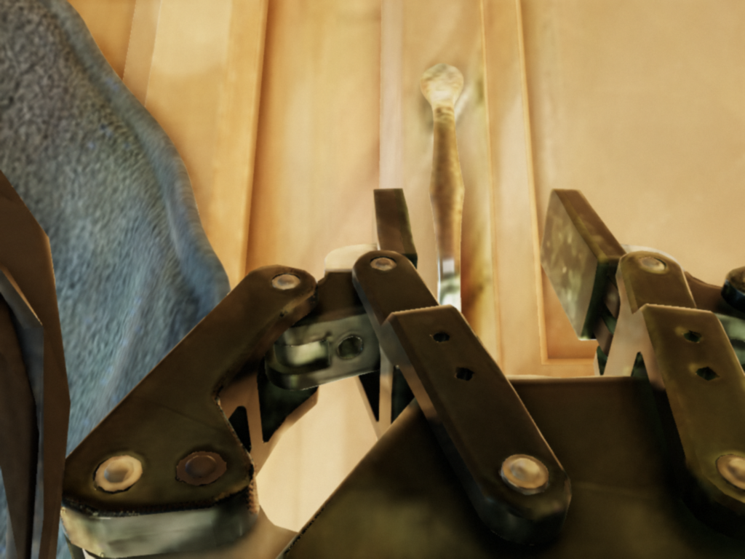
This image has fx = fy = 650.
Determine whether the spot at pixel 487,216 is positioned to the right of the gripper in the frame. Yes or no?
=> yes
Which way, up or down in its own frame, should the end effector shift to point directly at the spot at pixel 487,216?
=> down
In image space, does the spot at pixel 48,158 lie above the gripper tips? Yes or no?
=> yes
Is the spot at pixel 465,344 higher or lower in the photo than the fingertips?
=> lower
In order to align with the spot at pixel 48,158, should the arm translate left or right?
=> left
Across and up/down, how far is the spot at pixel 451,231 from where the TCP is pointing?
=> left by 2mm, down by 12mm
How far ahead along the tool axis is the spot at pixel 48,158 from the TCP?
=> about 63mm
